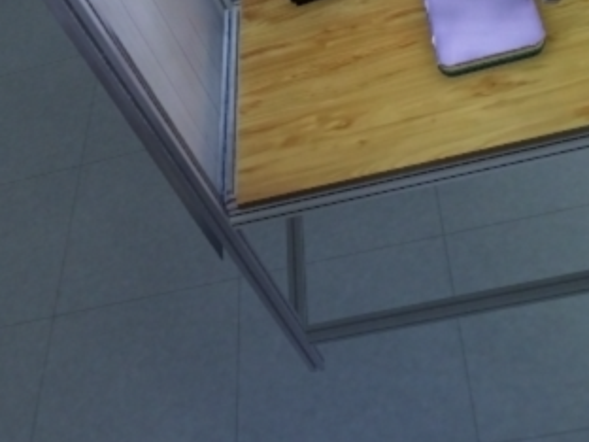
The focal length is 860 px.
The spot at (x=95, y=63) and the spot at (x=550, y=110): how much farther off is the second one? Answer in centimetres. The spot at (x=550, y=110) is 22 centimetres farther back.
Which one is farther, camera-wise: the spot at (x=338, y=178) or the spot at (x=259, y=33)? The spot at (x=259, y=33), I'd say.
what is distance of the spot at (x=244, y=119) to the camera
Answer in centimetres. The camera is 182 centimetres from the spot at (x=244, y=119).
